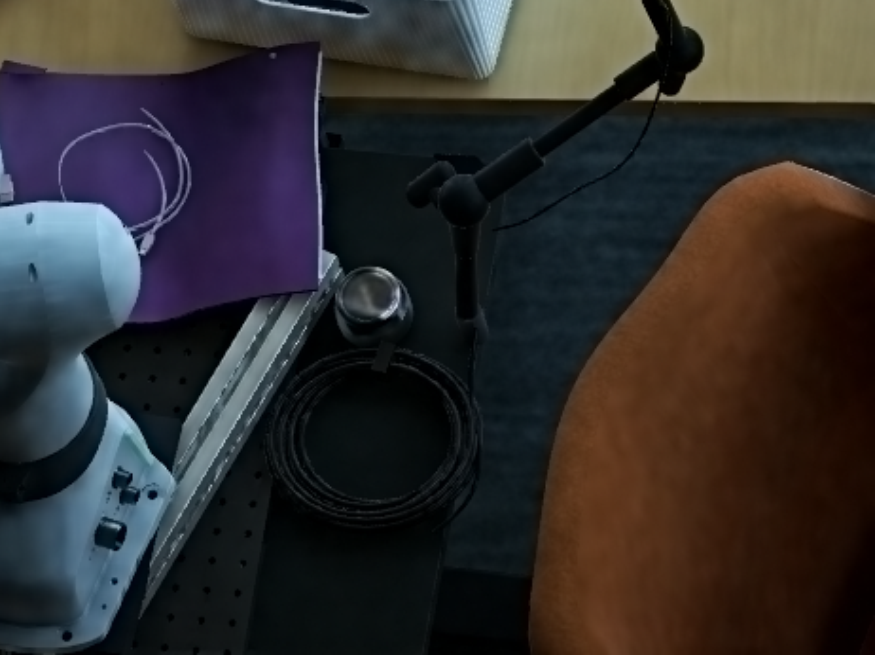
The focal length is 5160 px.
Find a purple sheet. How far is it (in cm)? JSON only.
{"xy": [275, 194], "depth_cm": 419.6}
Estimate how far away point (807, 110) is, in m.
4.232
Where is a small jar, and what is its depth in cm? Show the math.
Pixel: (366, 317)
Edges: (333, 306), (412, 306)
Size in pixels = 412 − 333 = 79 px
Real size ≈ 6.4 cm
Distance from the camera = focal length × real size / size in pixels = 5160 × 6.4 / 79 = 418.0 cm
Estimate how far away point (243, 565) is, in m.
4.099
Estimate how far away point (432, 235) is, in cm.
421.1
